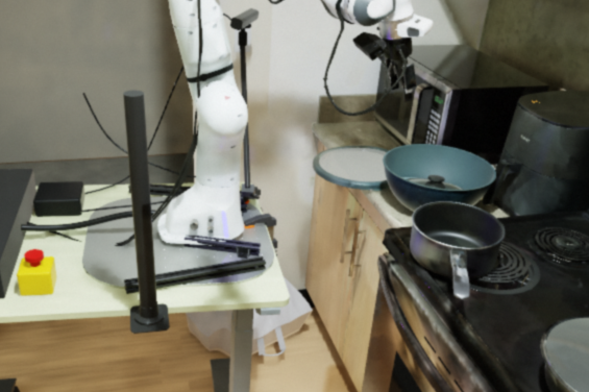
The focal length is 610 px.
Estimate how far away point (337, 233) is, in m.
2.179
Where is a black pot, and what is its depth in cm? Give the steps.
Location: (469, 240)
Edges: (416, 208), (491, 269)
Apparent size = sqrt((491 - 416)^2 + (269 - 208)^2) = 97 px
True size: about 20.7 cm
Depth = focal length * true size / apparent size = 610 * 20.7 / 97 = 130.2 cm
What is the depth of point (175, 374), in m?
2.311
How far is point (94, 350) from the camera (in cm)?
240.3
